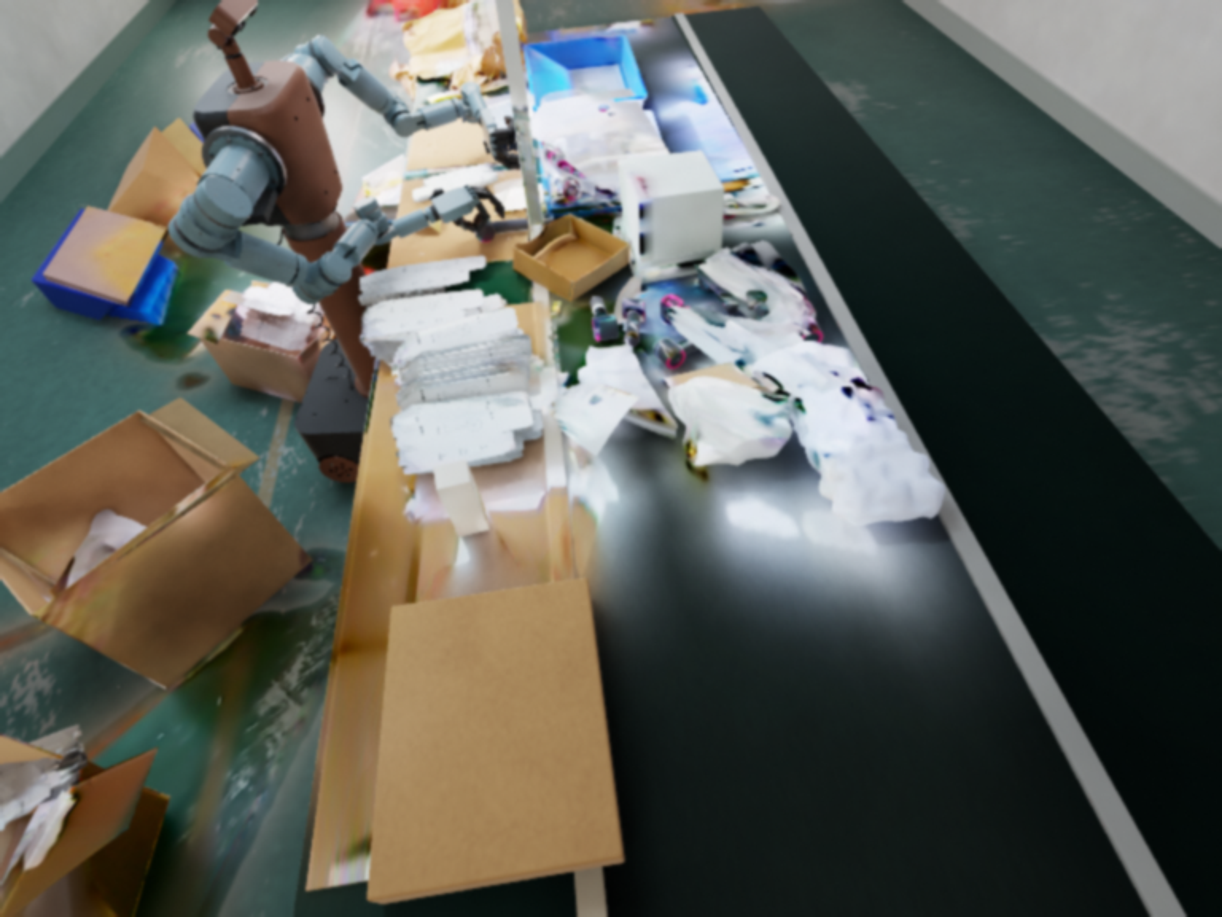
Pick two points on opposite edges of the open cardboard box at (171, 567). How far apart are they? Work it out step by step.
Real span ≈ 65.9 cm
Endpoints: (69, 452), (230, 633)
Span in pixels = √((230 - 69)² + (633 - 452)²) = 242 px
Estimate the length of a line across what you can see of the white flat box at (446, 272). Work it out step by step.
Real span ≈ 25.9 cm
Endpoints: (386, 280), (481, 268)
Span in pixels = √((481 - 386)² + (280 - 268)²) = 96 px
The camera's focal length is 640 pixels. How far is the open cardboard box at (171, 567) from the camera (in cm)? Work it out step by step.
Depth = focal length · real span / span in pixels = 640 · 65.9 / 242 = 174.3 cm
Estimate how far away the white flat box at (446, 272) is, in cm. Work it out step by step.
Depth = focal length · real span / span in pixels = 640 · 25.9 / 96 = 172.7 cm
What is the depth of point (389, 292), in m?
1.697
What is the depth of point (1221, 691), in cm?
99.4
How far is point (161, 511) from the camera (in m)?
2.023
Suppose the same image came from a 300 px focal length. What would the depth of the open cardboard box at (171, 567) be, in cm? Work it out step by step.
Depth = focal length · real span / span in pixels = 300 · 65.9 / 242 = 81.7 cm
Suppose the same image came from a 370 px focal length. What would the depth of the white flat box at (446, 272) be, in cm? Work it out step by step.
Depth = focal length · real span / span in pixels = 370 · 25.9 / 96 = 99.8 cm
